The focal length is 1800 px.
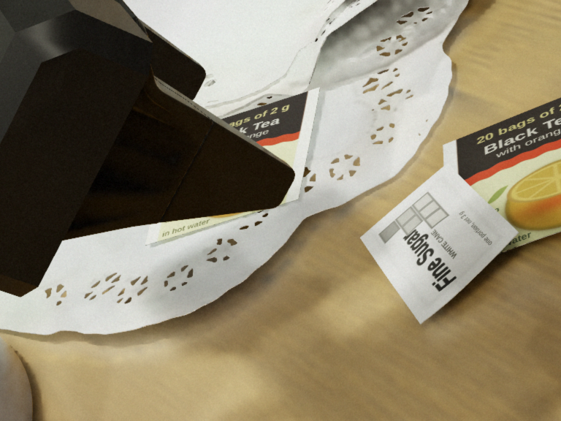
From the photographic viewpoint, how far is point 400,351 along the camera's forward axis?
49.9 cm

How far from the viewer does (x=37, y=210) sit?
0.369 metres

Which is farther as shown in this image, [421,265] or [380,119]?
[380,119]

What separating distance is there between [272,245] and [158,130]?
0.460 feet

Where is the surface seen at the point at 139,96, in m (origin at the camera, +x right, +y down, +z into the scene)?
(-0.032, -0.026, 0.409)

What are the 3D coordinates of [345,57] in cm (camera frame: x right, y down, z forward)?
(2.3, -5.3, 62.9)

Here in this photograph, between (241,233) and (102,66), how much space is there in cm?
21.3

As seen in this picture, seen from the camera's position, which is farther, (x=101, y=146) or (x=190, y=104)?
(x=190, y=104)

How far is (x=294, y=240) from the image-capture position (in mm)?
562

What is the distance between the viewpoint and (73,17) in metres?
0.359

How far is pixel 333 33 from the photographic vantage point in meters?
0.645

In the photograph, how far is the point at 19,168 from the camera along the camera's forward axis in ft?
1.192

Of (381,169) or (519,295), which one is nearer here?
(519,295)

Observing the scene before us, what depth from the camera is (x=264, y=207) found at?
17.75 inches

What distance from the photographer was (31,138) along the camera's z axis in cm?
36.1

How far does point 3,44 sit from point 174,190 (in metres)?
0.081

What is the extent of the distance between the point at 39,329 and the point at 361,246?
0.111m
